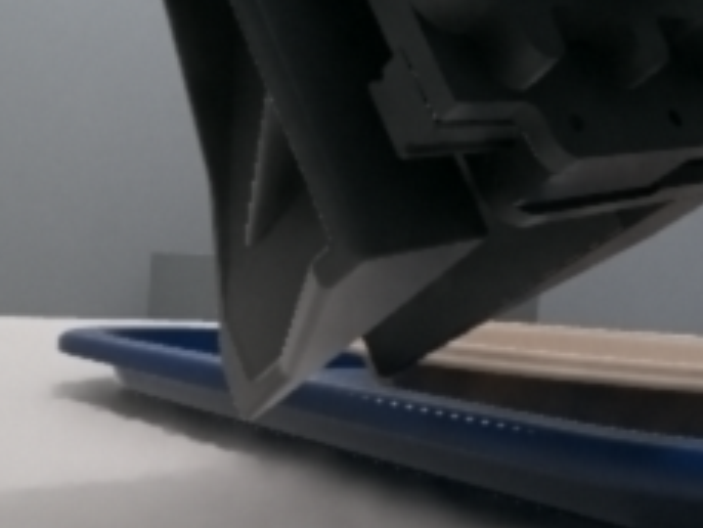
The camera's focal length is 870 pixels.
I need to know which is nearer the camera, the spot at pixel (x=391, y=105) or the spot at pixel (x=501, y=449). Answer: the spot at pixel (x=391, y=105)
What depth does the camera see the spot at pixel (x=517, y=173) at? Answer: ~100mm
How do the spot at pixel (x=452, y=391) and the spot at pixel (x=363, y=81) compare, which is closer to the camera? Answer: the spot at pixel (x=363, y=81)
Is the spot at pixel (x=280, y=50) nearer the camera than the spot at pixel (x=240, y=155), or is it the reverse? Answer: the spot at pixel (x=280, y=50)
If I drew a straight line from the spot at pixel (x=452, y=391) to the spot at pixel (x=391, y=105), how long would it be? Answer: ~154mm
